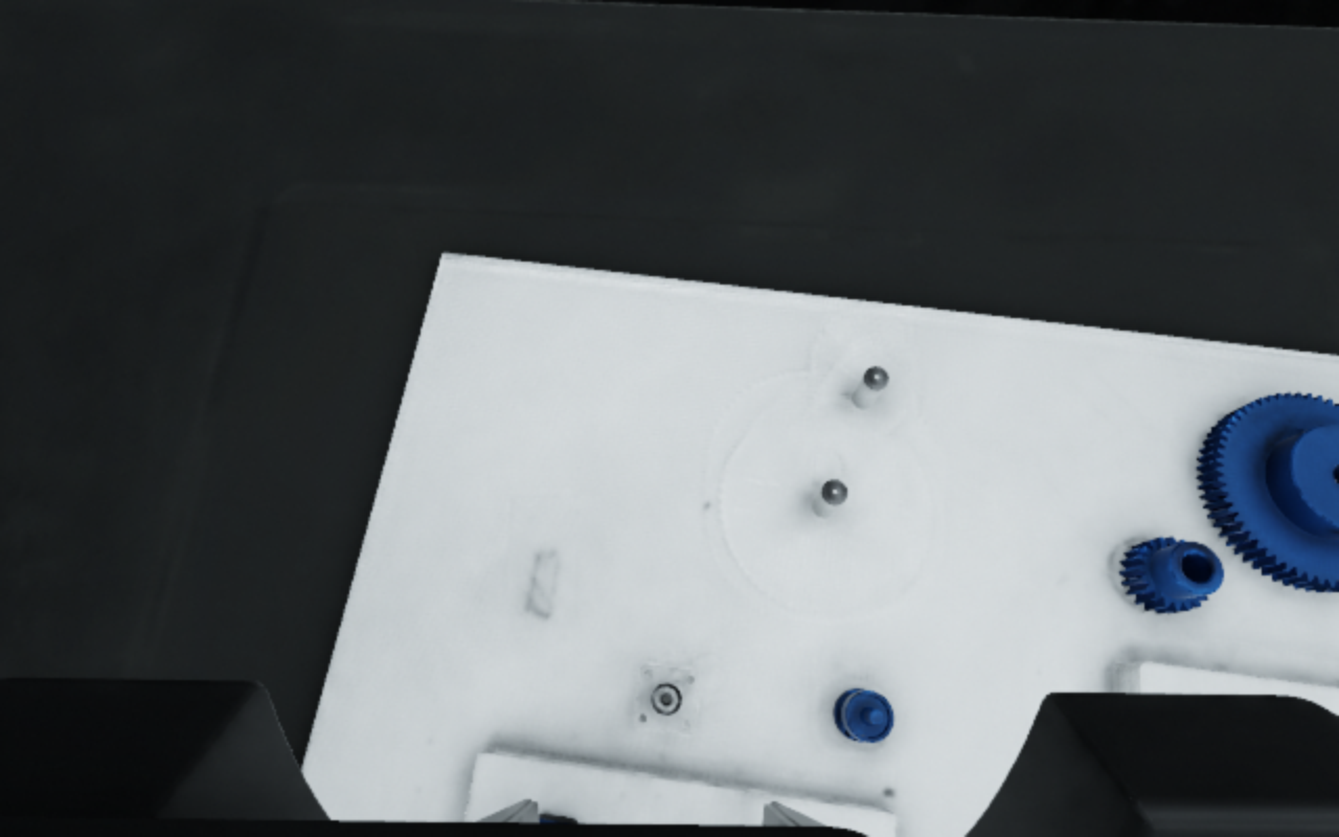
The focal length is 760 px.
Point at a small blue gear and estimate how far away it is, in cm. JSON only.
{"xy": [1164, 586], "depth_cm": 22.0}
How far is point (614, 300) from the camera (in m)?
0.268
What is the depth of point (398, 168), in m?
0.295
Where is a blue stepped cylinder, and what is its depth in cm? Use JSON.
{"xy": [875, 710], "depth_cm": 20.1}
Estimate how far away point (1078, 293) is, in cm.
27.5
